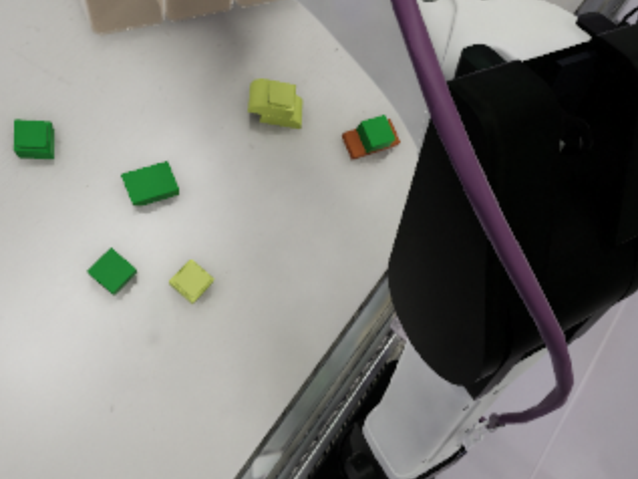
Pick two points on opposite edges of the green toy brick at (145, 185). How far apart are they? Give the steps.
Real span ≈ 4.8 cm
Opposite edges: (126, 191), (175, 177)
Span in pixels = √((175 - 126)² + (191 - 177)²) = 51 px
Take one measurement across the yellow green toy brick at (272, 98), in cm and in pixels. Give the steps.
Real span ≈ 5.0 cm
Opposite edges: (249, 94), (295, 102)
Span in pixels = √((295 - 249)² + (102 - 94)²) = 47 px
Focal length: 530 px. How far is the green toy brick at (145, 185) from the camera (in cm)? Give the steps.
Distance = focal length × real span / span in pixels = 530 × 4.8 / 51 = 49.9 cm
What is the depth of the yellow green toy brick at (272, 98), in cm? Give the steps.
Distance = focal length × real span / span in pixels = 530 × 5.0 / 47 = 56.4 cm
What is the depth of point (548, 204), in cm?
17.2
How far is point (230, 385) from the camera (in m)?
0.531
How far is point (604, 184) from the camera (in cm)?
21.4
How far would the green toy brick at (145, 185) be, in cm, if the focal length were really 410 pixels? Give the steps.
Distance = focal length × real span / span in pixels = 410 × 4.8 / 51 = 38.6 cm
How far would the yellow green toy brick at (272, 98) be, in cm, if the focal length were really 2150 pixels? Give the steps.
Distance = focal length × real span / span in pixels = 2150 × 5.0 / 47 = 228.7 cm
